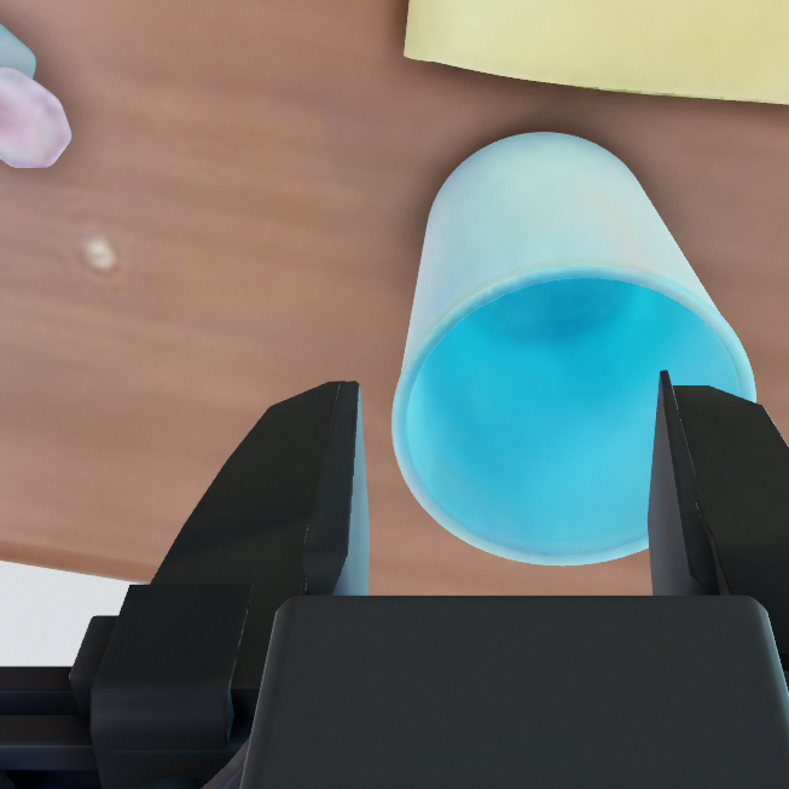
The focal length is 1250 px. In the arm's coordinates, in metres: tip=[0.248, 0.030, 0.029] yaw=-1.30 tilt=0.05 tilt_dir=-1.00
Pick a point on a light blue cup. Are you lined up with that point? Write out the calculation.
Light blue cup: at (512, 390)
Spot straight below the gripper: (477, 183)
Error right in the picture ≈ 0.005 m
Error up in the picture ≈ -0.031 m
Picture right, in the arm's axes = (cos(yaw), sin(yaw)) = (cos(-1.30), sin(-1.30)) = (0.267, -0.964)
Picture up, in the arm's axes = (-sin(yaw), cos(yaw)) = (0.964, 0.267)
Move = error right × picture right + error up × picture up = 0.005 × (0.267, -0.964) + (-0.031) × (0.964, 0.267) = (-0.029, -0.013) m
Target = tip + move = (0.248, 0.030) + (-0.029, -0.013) = (0.219, 0.017) m
Length of the move = √((-0.029)² + (-0.013)²) = 0.032 m
Lined up (within 0.02 m)? 0.032 ≥ 0.02, so no
